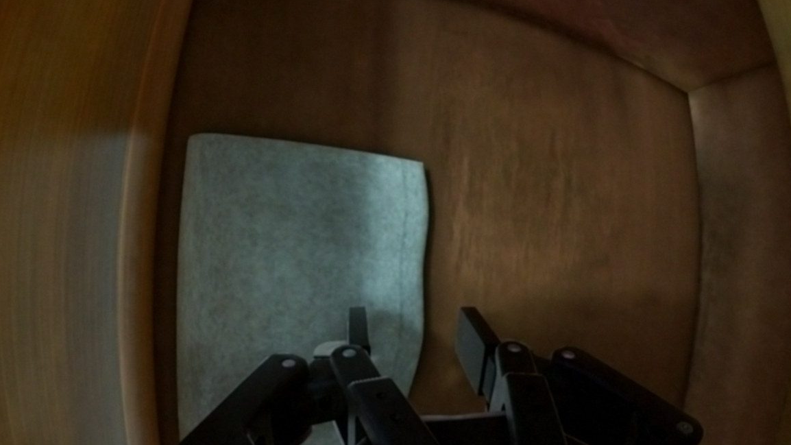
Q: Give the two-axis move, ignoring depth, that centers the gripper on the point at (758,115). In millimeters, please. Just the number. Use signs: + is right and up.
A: [271, 132]
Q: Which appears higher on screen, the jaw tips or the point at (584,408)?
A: the jaw tips
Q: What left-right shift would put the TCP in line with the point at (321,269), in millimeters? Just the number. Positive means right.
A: -39
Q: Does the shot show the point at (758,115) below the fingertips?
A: no
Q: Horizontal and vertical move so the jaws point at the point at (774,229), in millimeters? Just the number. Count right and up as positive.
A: [266, 52]
